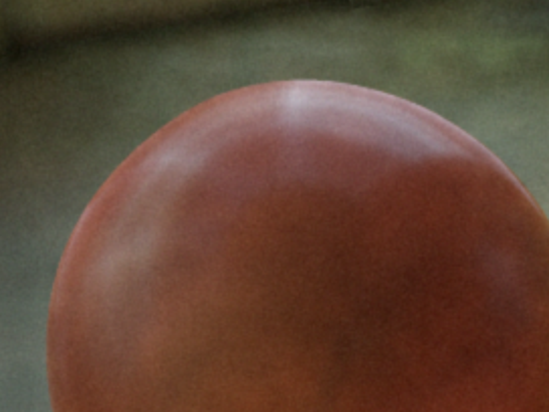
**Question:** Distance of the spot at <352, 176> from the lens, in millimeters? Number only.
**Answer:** 115

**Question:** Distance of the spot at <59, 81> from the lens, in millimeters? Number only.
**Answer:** 251

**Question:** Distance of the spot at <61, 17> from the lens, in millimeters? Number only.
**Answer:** 259

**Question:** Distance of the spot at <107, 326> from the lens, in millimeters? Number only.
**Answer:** 116

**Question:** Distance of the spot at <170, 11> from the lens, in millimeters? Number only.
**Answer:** 263

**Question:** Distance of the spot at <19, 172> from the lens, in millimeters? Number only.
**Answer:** 228

